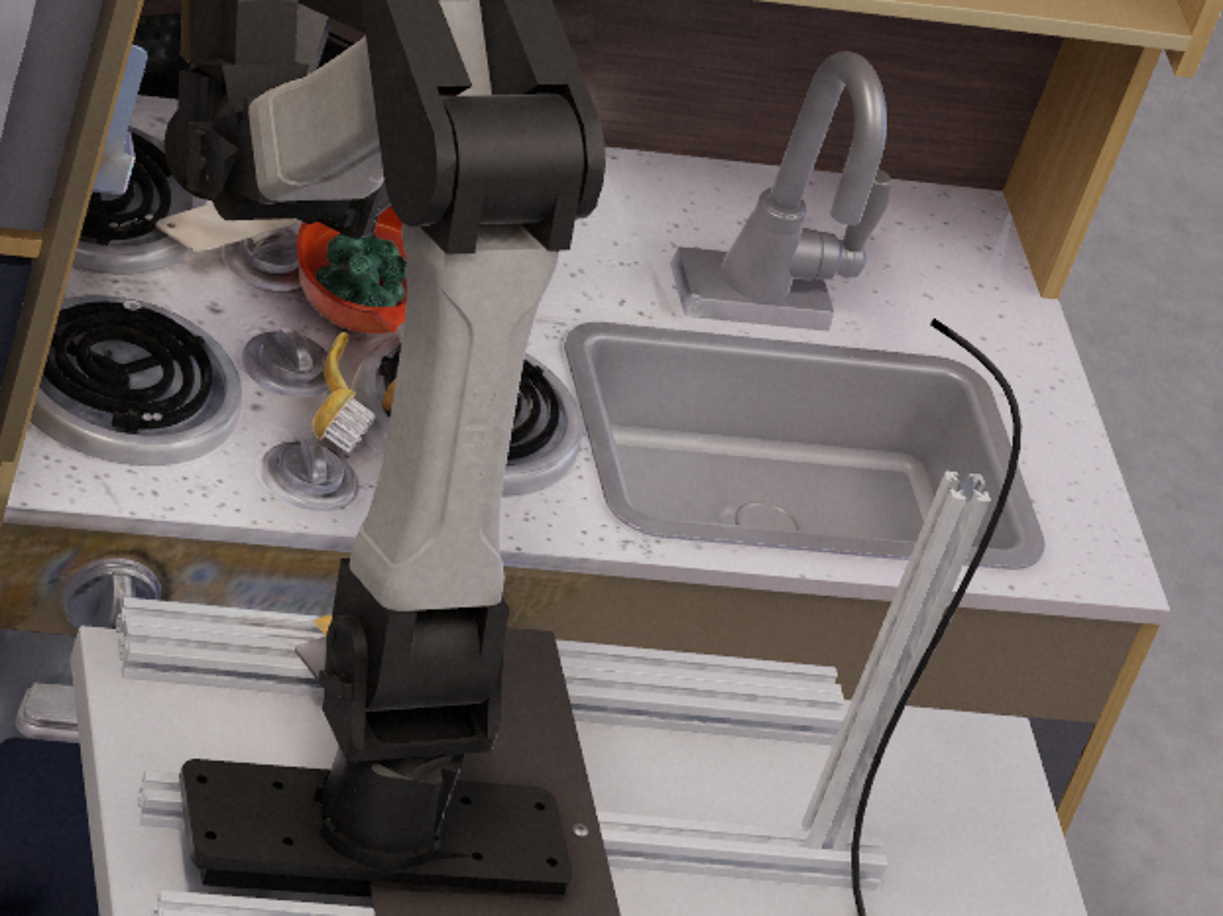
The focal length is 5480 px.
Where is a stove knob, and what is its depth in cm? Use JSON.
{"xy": [321, 462], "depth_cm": 303.3}
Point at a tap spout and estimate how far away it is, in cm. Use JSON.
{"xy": [872, 146], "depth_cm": 313.4}
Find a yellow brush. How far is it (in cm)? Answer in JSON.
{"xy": [352, 419], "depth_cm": 306.4}
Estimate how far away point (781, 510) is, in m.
3.245
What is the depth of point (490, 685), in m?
2.735
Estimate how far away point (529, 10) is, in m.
2.667
